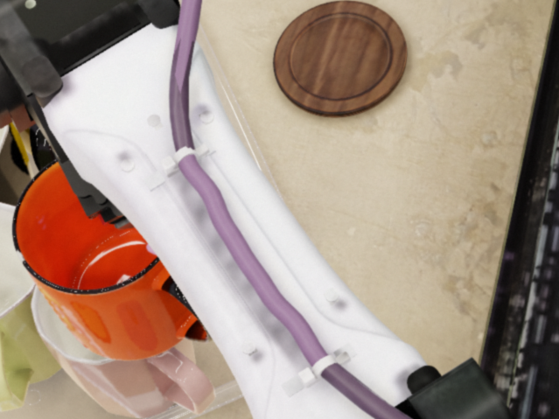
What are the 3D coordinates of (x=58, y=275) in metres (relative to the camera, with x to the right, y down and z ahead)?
(-0.121, 0.036, 1.019)

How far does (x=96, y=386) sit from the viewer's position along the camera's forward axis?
1.085 metres

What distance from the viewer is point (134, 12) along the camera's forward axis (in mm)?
701

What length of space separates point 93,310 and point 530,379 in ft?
1.004

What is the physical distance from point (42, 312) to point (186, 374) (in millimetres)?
97

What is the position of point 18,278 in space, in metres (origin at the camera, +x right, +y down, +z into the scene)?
(-0.166, 0.044, 1.184)

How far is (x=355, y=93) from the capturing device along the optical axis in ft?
4.068

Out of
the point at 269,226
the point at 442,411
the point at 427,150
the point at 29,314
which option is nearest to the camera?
the point at 442,411

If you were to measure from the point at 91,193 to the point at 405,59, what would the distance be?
409mm

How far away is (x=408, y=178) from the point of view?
120.8 cm

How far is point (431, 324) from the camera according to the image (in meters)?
1.155

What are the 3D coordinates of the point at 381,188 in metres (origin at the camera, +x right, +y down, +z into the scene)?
(0.066, -0.014, 1.207)

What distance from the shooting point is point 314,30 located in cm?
126.9

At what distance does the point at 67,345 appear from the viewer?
1.124 m

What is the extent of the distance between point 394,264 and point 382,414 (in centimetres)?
57.2

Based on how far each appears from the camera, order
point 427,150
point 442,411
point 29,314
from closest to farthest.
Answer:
point 442,411 → point 29,314 → point 427,150

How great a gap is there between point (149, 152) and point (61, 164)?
0.220 meters

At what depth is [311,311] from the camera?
0.640 meters

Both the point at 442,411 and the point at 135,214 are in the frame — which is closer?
the point at 442,411

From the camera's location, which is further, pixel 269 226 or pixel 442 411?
pixel 269 226

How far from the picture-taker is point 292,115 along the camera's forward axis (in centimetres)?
124.5

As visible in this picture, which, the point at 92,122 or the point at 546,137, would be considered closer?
the point at 92,122

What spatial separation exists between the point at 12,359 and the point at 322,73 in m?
0.293
